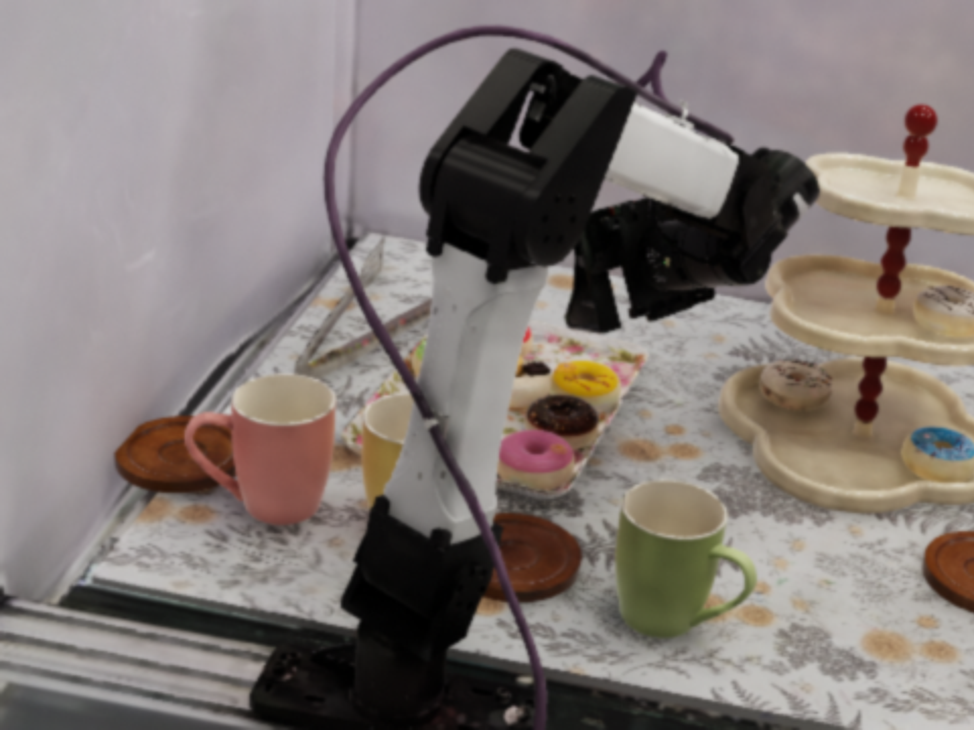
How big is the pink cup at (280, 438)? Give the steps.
Actual span: about 11.6 cm
Endpoints: (229, 490), (330, 389)
Span in the image = sqrt((330 - 229)^2 + (490 - 389)^2) = 143 px
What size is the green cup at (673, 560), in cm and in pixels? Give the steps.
Actual span: about 11.8 cm
Endpoints: (635, 484), (704, 622)
Span in the image = sqrt((704 - 635)^2 + (622 - 484)^2) = 154 px
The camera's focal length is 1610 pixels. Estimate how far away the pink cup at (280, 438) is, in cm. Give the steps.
Depth = focal length * actual span / span in the image = 1610 * 11.6 / 143 = 130.6 cm
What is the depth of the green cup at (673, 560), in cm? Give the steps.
Depth = focal length * actual span / span in the image = 1610 * 11.8 / 154 = 123.4 cm
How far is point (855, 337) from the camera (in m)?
1.41
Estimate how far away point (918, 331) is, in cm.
147.2
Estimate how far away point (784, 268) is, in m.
1.56
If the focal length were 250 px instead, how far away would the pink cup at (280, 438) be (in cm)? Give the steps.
Depth = focal length * actual span / span in the image = 250 * 11.6 / 143 = 20.3 cm
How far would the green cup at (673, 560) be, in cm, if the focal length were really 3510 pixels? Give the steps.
Depth = focal length * actual span / span in the image = 3510 * 11.8 / 154 = 268.9 cm
